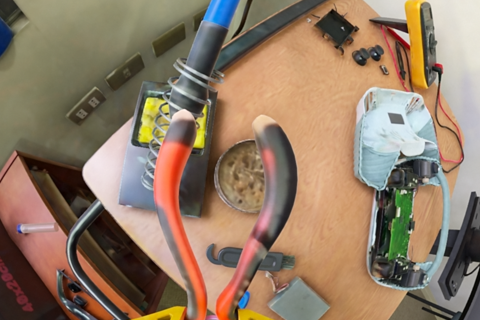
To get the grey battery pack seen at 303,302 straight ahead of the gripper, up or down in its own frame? down
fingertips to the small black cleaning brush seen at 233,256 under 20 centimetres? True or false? true
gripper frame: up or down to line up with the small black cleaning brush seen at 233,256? down
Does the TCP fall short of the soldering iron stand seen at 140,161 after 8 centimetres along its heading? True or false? true
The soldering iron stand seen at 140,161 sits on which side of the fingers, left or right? left
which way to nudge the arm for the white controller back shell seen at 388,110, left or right right
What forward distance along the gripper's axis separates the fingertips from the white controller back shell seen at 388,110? 0.168 metres
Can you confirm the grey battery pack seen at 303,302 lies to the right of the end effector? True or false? true
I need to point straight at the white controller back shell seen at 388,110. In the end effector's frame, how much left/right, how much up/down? right: 0.211 metres, up: 0.091 metres
